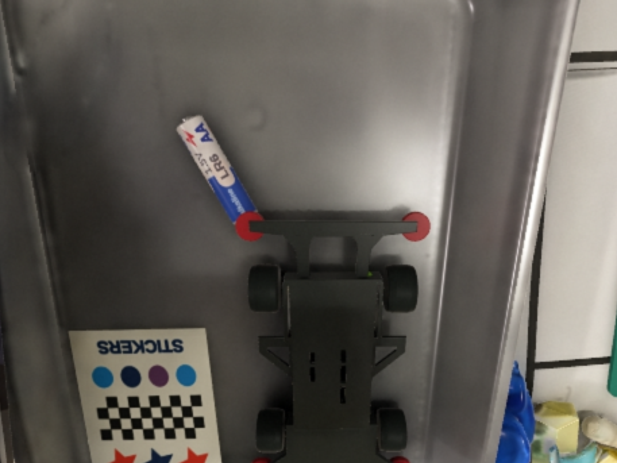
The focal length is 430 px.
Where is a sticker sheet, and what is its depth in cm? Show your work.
Pixel: (153, 420)
Edges: (83, 414), (214, 398)
Size in pixels = √((214 - 83)² + (414 - 398)²) = 132 px
Physical size ≈ 7.2 cm
Depth = focal length · physical size / size in pixels = 430 · 7.2 / 132 = 23.5 cm
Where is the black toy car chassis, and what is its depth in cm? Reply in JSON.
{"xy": [327, 429], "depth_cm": 22.4}
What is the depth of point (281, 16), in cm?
18.7
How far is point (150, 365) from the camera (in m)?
0.228
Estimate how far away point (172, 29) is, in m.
0.188
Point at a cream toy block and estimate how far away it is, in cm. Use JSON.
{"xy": [555, 440], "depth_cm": 23.5}
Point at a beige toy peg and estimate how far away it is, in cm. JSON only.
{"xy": [616, 439], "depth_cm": 23.7}
